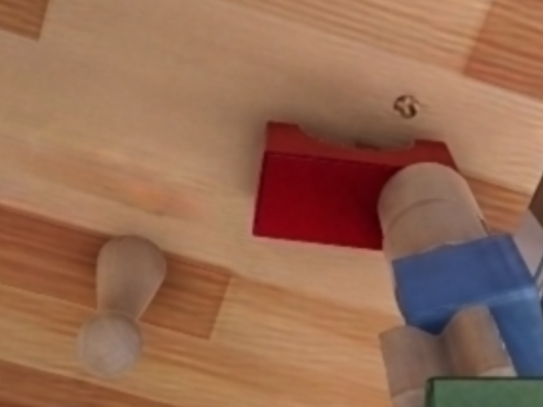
Order the blue block located at x=488, y=276 and the red arch block located at x=333, y=182 by distance to the camera: which is closest? Answer in JSON. Answer: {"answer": "blue block"}
Order point x=538, y=132 and the plain wooden cross-shaped block located at x=471, y=348 by distance to the camera: which is closest? Answer in JSON. Answer: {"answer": "plain wooden cross-shaped block located at x=471, y=348"}
Order point x=301, y=264 and point x=293, y=192 by distance to the camera: which is closest? Answer in JSON. Answer: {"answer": "point x=293, y=192"}
